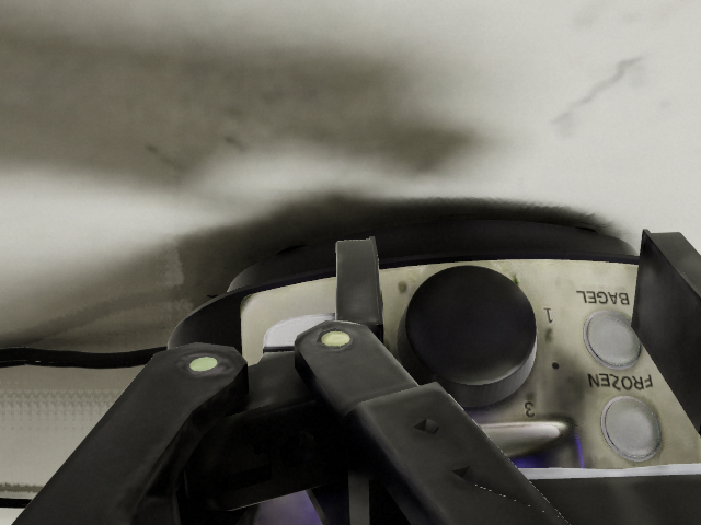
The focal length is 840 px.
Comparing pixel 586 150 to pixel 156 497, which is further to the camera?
pixel 586 150

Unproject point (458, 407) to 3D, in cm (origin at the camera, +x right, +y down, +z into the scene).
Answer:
(1.2, 1.7, 9.7)

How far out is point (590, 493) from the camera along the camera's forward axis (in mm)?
93

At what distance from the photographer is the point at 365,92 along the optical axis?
16.8cm

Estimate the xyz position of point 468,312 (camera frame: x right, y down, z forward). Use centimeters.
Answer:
(2.4, 1.0, 17.1)

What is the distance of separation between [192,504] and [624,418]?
96 millimetres

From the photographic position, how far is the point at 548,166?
0.196 m

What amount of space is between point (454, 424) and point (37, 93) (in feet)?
0.365

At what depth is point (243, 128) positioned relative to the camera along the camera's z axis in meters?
0.176

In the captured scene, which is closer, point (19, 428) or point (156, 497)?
point (156, 497)

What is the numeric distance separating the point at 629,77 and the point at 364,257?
67 mm

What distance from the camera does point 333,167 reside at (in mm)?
191

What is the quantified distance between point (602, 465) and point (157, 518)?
10.5cm

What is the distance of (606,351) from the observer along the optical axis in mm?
182

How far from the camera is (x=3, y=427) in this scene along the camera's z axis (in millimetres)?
341

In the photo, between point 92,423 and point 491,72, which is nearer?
point 491,72

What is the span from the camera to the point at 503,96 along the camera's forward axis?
0.172 metres
